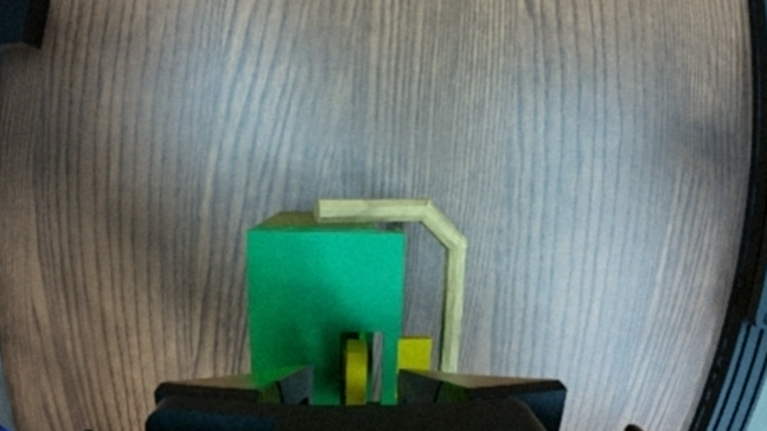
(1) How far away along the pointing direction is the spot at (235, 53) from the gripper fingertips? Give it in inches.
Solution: 3.5 inches
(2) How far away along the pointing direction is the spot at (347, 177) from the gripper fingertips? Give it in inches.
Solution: 3.6 inches
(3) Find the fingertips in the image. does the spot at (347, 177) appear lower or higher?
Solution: higher
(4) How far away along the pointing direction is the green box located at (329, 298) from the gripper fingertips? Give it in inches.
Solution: 0.6 inches
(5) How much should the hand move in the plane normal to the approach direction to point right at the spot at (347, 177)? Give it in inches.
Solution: 0.1 inches left and 2.9 inches up
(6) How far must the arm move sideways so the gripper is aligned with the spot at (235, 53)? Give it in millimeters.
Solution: 63 millimeters left
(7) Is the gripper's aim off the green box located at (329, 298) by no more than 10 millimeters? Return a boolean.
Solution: false
